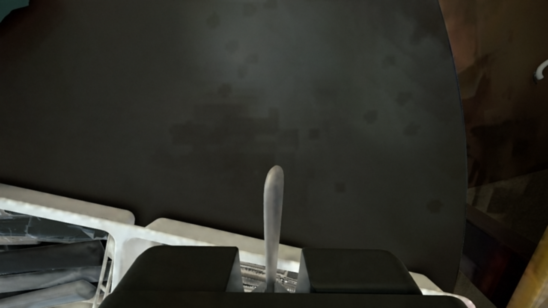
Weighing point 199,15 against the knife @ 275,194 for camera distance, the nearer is the knife @ 275,194.
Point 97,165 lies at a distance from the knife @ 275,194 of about 170mm.
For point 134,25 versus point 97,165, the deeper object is point 97,165.
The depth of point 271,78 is 183mm.
